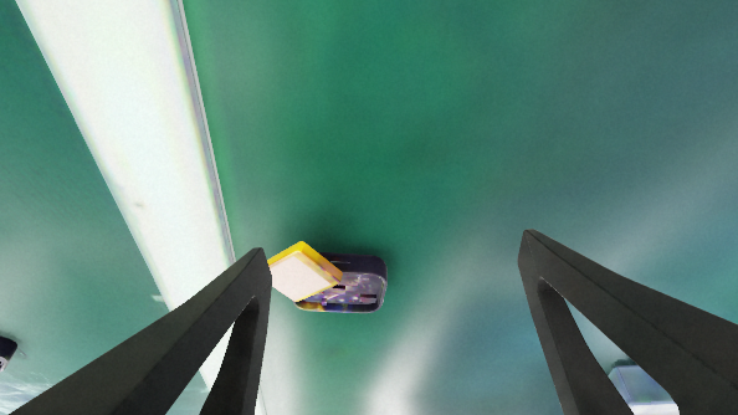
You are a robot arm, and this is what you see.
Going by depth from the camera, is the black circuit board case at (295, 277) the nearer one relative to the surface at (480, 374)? yep
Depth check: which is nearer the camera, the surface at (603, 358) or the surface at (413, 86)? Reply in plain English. Looking at the surface at (603, 358) and the surface at (413, 86), the camera sits closer to the surface at (413, 86).
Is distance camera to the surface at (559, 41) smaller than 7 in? yep
